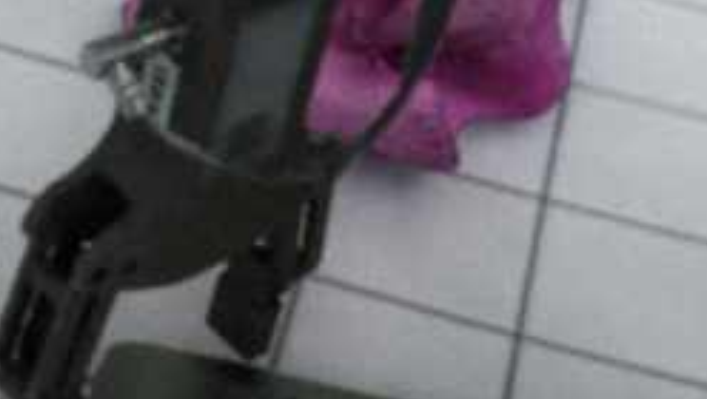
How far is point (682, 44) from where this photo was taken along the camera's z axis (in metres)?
0.806

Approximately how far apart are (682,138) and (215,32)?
30.8 cm

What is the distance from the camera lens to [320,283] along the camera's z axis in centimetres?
66.5

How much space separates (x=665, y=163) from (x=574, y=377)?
11.9 centimetres

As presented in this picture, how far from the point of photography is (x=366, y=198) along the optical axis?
0.701 m

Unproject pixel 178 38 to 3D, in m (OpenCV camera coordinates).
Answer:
(-0.039, -0.036, 0.492)

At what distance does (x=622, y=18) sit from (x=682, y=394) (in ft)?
0.646

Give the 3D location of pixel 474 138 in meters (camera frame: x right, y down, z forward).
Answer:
(0.040, -0.020, 0.737)

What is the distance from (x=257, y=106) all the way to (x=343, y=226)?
0.562ft

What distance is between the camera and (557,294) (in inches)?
26.87

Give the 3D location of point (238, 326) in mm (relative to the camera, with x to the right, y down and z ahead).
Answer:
(-32, 35, 604)

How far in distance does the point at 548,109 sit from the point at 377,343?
0.137 meters

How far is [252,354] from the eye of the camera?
605 millimetres

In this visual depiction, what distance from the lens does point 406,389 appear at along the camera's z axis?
63.6cm

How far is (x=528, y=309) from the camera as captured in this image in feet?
2.213

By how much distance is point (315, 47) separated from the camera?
1.715 ft

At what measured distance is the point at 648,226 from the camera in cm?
71.8

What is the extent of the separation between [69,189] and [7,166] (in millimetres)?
162
